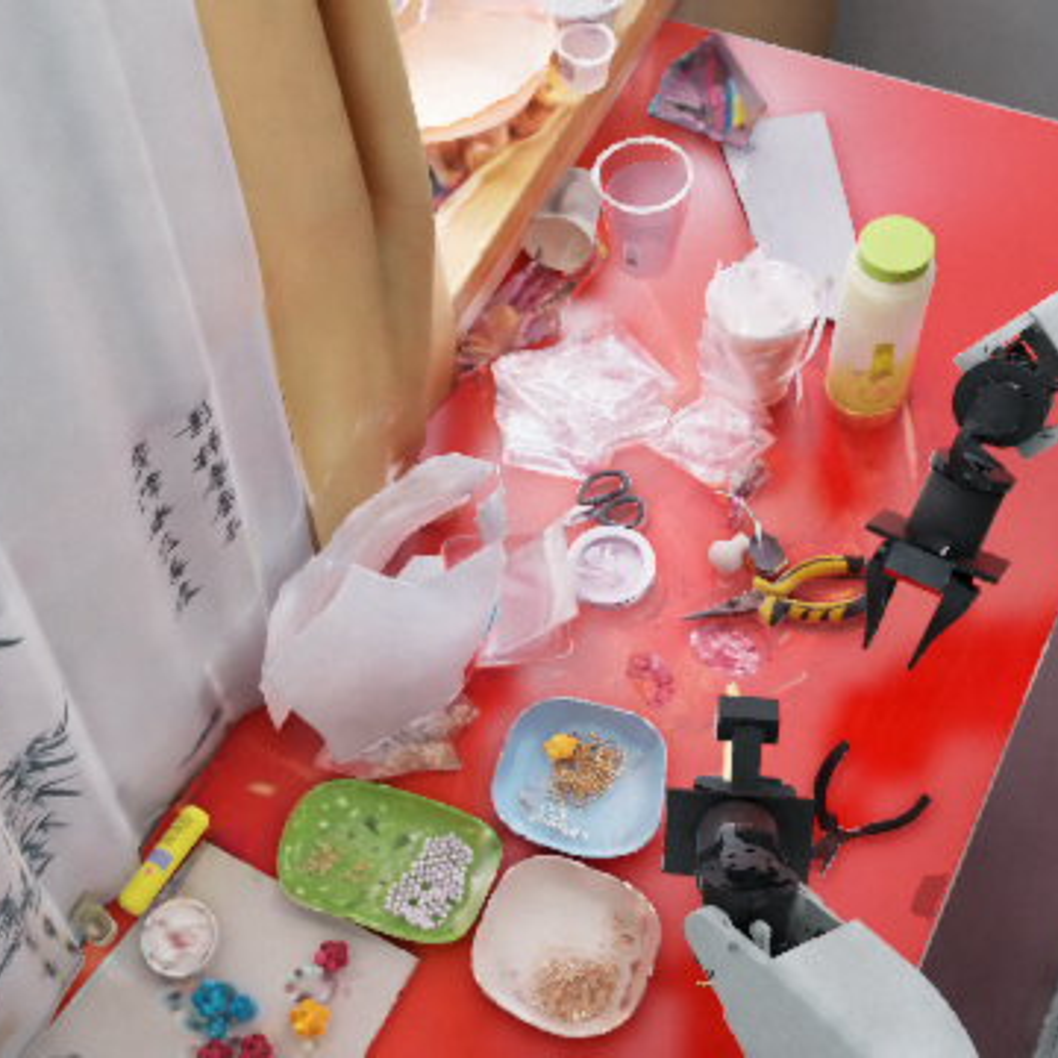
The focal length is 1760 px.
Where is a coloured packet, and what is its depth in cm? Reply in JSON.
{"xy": [718, 83], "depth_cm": 184.1}
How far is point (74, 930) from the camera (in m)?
1.458
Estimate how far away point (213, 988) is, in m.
1.407
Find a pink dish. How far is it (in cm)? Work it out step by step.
Pixel: (509, 944)
Opposite edges: (482, 914), (649, 981)
Size in pixels = √((649 − 482)² + (981 − 914)²) = 180 px
Real size ≈ 13.7 cm
Distance = focal length × real size ÷ size in pixels = 1760 × 13.7 ÷ 180 = 134.0 cm
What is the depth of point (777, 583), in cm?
152.4
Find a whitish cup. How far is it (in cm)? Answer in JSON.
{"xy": [548, 242], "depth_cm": 176.9}
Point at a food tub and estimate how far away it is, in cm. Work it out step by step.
Pixel: (756, 289)
Opposite edges: (711, 402), (789, 264)
Size in pixels = √((789 − 711)² + (402 − 264)²) = 159 px
Real size ≈ 14.3 cm
Distance = focal length × real size ÷ size in pixels = 1760 × 14.3 ÷ 159 = 158.3 cm
